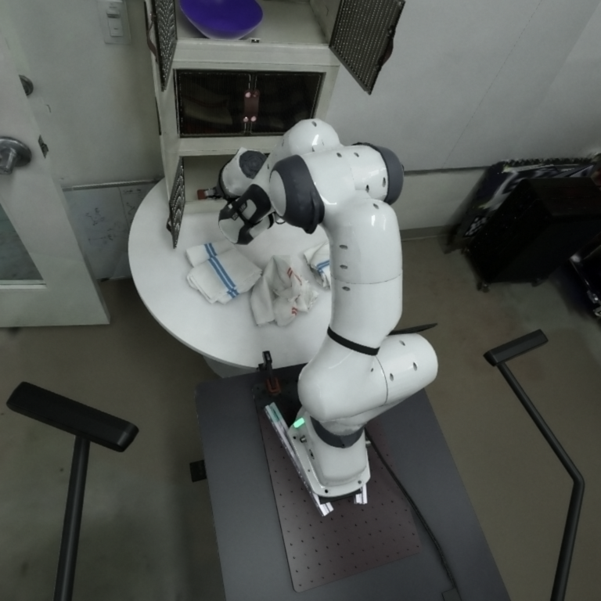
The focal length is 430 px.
1. How far does the camera sit from the white towel seen at x=276, y=284? A rough figure will do. Reply in plain English.
The white towel seen at x=276, y=284 sits about 1.3 meters away.
2. How far does the camera sit from pixel x=541, y=372? A rough figure will do. Reply in plain English.
Pixel x=541, y=372 sits about 2.3 meters away.
3. How far does the camera sit from pixel x=488, y=548? A rough figure will do. Reply in plain English.
Pixel x=488, y=548 sits about 1.0 meters away.
